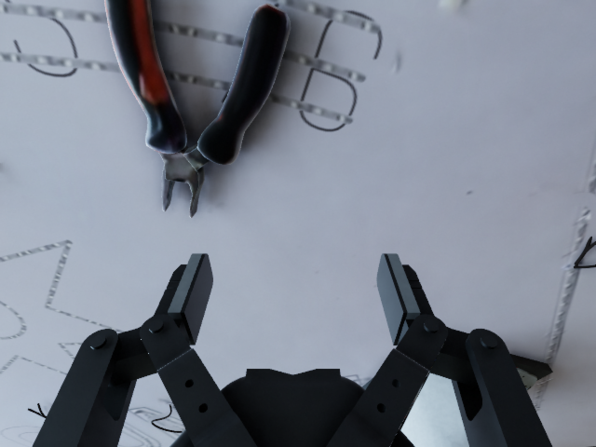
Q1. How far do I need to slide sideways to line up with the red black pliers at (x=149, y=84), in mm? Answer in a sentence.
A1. The left-right offset of the red black pliers at (x=149, y=84) with respect to the end effector is 92 mm to the left.

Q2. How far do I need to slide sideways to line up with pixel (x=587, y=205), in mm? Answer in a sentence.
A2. The left-right offset of pixel (x=587, y=205) with respect to the end effector is 254 mm to the right.

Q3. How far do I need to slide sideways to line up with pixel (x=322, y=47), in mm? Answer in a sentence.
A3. The left-right offset of pixel (x=322, y=47) with respect to the end effector is 18 mm to the right.

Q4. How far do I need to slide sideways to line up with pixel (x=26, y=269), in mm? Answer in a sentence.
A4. The left-right offset of pixel (x=26, y=269) with respect to the end effector is 285 mm to the left.

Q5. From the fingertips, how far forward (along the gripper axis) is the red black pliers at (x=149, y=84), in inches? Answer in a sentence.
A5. The approach depth from the fingertips to the red black pliers at (x=149, y=84) is about 4 in.

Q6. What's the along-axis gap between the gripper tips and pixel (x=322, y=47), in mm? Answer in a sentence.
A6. Along where the gripper points, the separation between its tips and pixel (x=322, y=47) is 110 mm.

